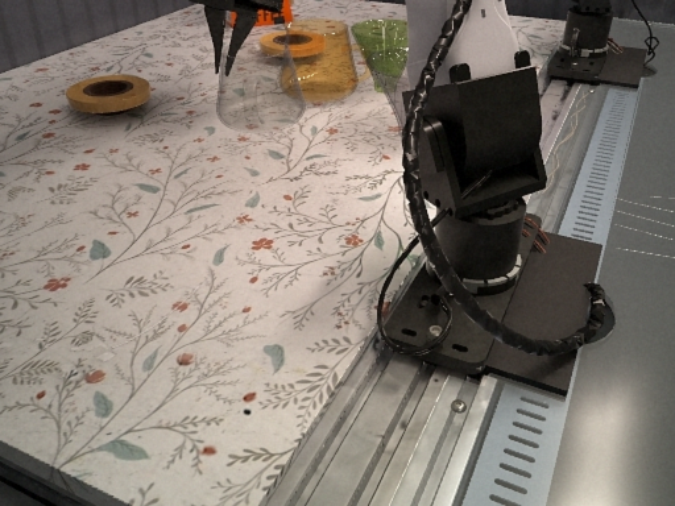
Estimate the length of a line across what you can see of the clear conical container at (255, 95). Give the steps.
True span: about 9.1 cm
Edges: (218, 86), (300, 86)
Span in the image = 300 - 218 = 82 px
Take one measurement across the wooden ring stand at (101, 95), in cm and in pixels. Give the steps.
True span: about 9.9 cm
Edges: (65, 95), (151, 95)
Span in the image = 151 - 65 = 86 px
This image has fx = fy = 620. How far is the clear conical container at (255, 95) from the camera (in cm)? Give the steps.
Distance from the camera = focal length * true span / span in the image = 620 * 9.1 / 82 = 68.8 cm
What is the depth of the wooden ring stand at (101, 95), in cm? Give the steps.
Distance from the camera = focal length * true span / span in the image = 620 * 9.9 / 86 = 71.4 cm
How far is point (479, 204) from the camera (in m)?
0.411
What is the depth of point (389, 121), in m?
0.746
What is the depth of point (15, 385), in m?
0.391
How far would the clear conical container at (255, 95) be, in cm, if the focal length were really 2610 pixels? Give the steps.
Distance from the camera = focal length * true span / span in the image = 2610 * 9.1 / 82 = 289.6 cm
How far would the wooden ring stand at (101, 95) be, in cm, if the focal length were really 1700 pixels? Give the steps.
Distance from the camera = focal length * true span / span in the image = 1700 * 9.9 / 86 = 195.7 cm
